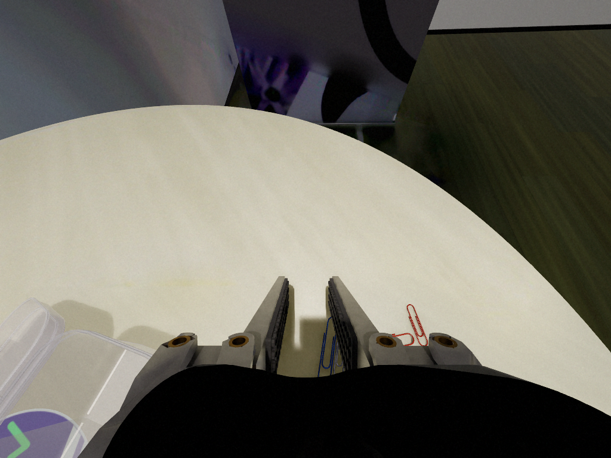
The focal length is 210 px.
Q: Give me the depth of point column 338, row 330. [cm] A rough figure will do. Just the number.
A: 10
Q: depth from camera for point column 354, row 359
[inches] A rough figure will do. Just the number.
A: 3
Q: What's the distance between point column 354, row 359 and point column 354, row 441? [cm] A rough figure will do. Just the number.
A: 7
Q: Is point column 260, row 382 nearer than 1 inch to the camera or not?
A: Yep
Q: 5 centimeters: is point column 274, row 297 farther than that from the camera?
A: Yep
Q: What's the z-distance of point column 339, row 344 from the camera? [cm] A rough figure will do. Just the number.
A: 10
